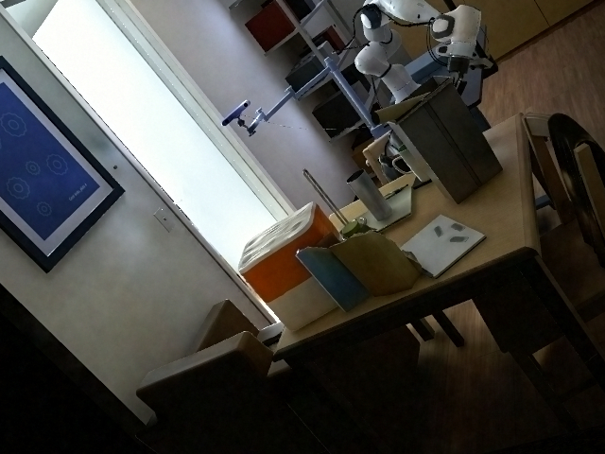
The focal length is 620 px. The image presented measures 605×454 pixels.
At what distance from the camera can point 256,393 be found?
2179 millimetres

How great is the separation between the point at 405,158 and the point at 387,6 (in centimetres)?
62.1

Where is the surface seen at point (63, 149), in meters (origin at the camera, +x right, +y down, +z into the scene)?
(-1.051, -0.339, 2.724)

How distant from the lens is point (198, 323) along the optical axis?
295.0 centimetres

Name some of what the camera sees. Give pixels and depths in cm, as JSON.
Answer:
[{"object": "steel tumbler", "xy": [360, 188], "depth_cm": 225.3}, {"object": "flat white square slab", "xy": [439, 249], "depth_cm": 188.2}, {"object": "blue packaging", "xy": [350, 290], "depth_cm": 193.5}, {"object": "gray tall bin", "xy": [468, 167], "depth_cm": 203.0}]

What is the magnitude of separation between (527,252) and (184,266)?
6.021 ft

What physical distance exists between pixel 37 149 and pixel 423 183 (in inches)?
63.13

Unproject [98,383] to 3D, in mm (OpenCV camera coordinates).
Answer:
(-832, 639, 2529)

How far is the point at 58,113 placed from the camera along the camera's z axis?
280.8cm

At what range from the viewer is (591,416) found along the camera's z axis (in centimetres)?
205.7

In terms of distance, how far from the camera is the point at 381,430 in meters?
2.317

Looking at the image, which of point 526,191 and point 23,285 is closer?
point 526,191

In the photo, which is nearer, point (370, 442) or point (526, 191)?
point (526, 191)

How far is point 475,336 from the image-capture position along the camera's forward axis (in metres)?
2.764

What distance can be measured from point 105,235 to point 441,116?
155.5 cm

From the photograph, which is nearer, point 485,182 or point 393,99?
point 485,182

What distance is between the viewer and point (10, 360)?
2473 mm

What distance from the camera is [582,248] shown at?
1.987m
